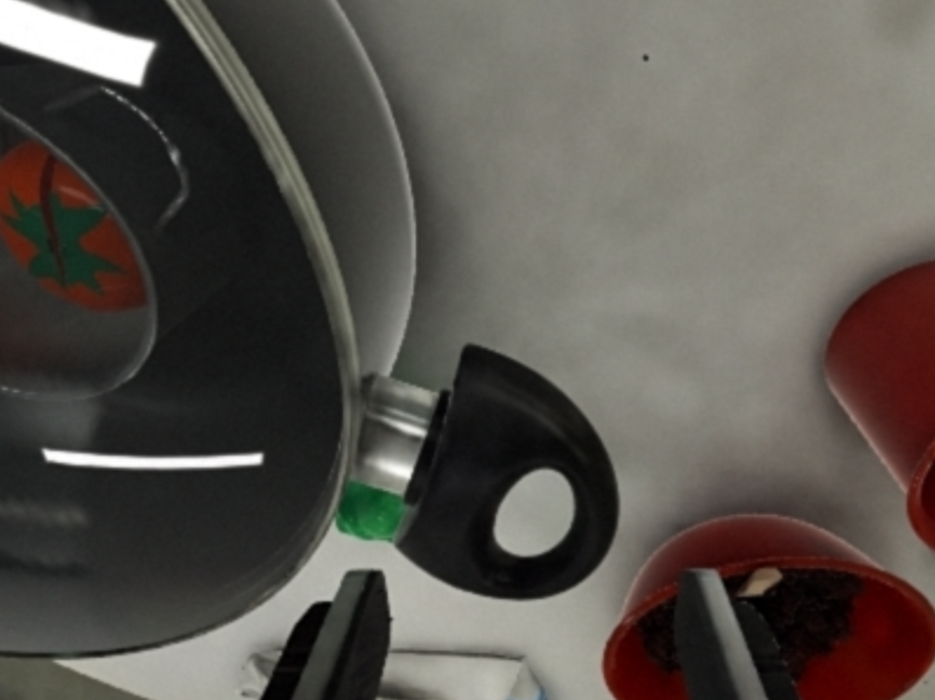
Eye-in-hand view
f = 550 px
**vertical distance from gripper axis to the red bowl at [860, 663] (gripper frame)?**
down by 187 millimetres

**For pointing straight at the spot at pixel [877, 308], is the needed shift up or down in the camera frame?**
up

**In image terms, is the red bowl at [860, 663] left of the end effector?**
nope

**If I'm looking through this camera, how far away is the red bowl at [860, 663]?**
around 301 millimetres

**I'd like the distance from the camera to the spot at pixel [877, 308].**
around 212 millimetres

**Is the spot at pixel [877, 308] left or right of the gripper, and by how much?**
right by 132 millimetres

